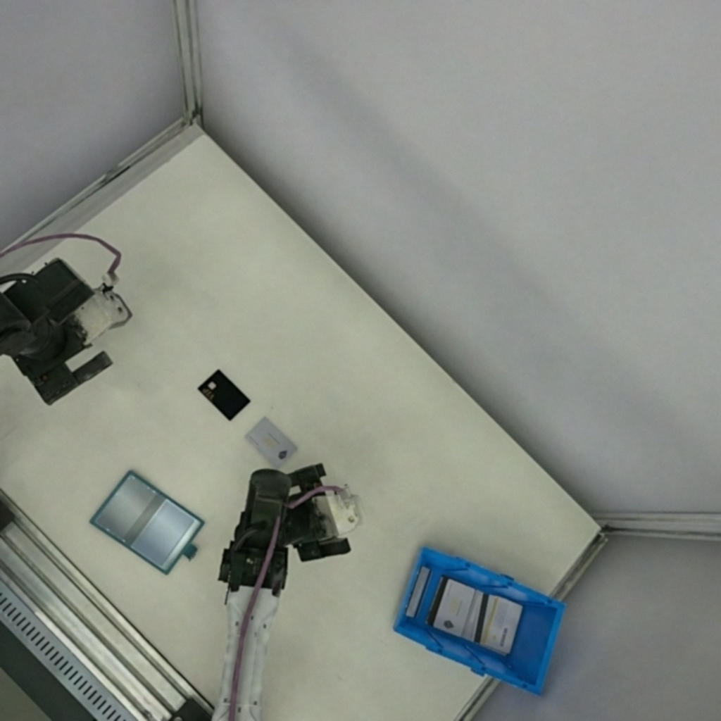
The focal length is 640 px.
please estimate depth for the blue plastic tray at pixel 524,657
Answer in cm. Return JSON.

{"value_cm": 110.6}

From where this photo was taken, how far away is the surface at 512,621 in cm? Return JSON.

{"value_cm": 116.6}

Check whether the distance from the camera to the black card at pixel 226,403 is below 48 centimetres. Return JSON.

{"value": false}

Please report the distance between the lens and the teal card holder at pixel 148,530. Answer in cm. Return JSON.

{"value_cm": 108.3}

what's the real distance the surface at 168,60 to the teal card holder at pixel 148,530
Answer in cm. Return JSON.

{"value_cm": 83.5}

i need the depth for the white grey card at pixel 410,610
Answer in cm. Return JSON.

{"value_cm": 111.1}

depth check: the surface at 8,8 beyond the surface at 691,596? Return JSON.

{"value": false}

